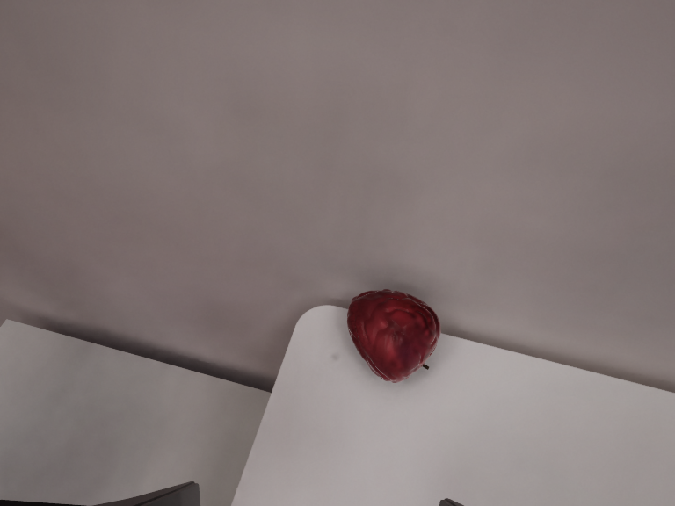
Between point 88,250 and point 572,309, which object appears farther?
point 88,250

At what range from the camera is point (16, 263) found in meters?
0.580

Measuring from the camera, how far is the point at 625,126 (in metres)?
0.226

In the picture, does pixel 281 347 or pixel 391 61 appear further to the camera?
pixel 281 347

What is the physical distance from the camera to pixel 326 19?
0.731 feet

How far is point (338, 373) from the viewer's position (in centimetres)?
38.0

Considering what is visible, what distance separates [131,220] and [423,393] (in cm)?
29.5

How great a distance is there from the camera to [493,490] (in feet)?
1.097

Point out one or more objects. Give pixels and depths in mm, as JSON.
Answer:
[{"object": "red apple", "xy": [383, 333], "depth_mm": 336}]

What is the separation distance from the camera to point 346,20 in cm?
22.0

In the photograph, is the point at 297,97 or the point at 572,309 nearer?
the point at 297,97

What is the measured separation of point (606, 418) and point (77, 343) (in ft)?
2.192

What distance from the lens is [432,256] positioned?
1.141 ft

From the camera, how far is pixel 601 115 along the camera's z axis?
0.225 m

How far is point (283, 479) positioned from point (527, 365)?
0.707 ft

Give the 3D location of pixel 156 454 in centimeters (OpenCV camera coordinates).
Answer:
(-23.2, 25.8, 59.9)

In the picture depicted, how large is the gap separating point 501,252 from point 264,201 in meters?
0.174

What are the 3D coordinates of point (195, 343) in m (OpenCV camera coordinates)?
(-0.196, 0.126, 0.647)
